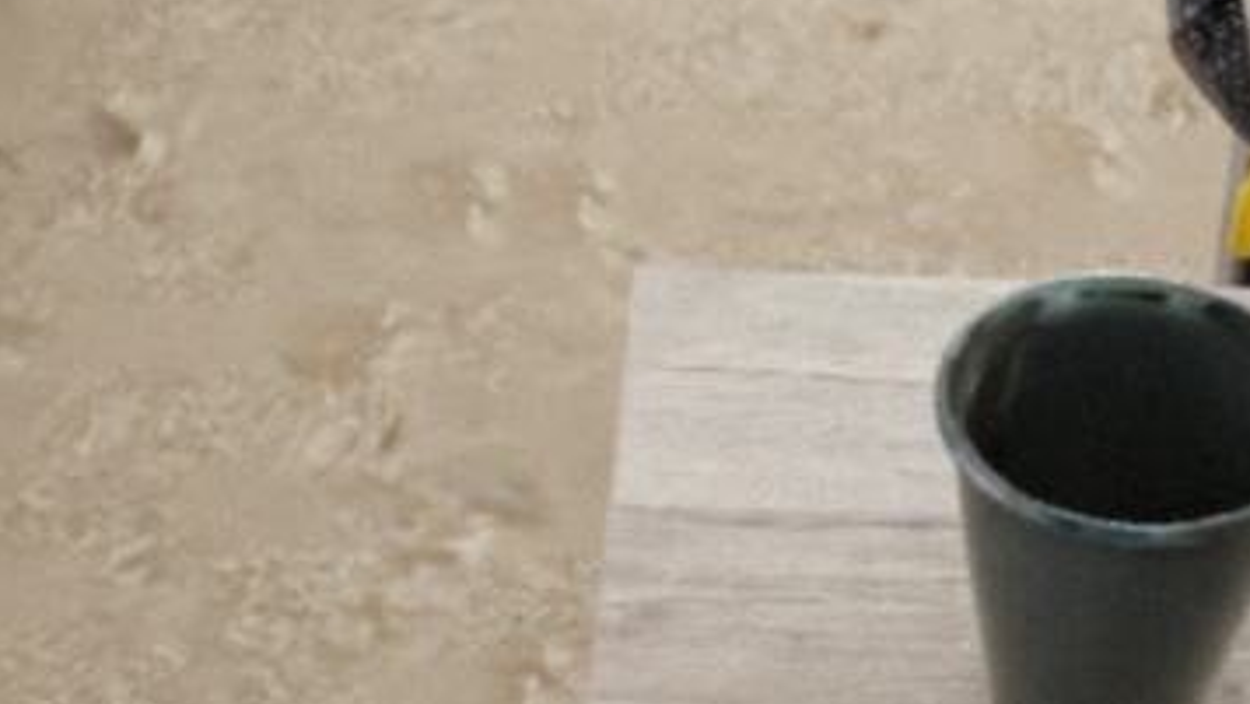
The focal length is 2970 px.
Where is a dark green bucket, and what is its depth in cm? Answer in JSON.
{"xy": [1101, 527], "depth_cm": 121.2}
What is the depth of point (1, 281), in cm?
272.0
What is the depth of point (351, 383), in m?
2.65
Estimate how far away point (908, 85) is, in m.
3.05
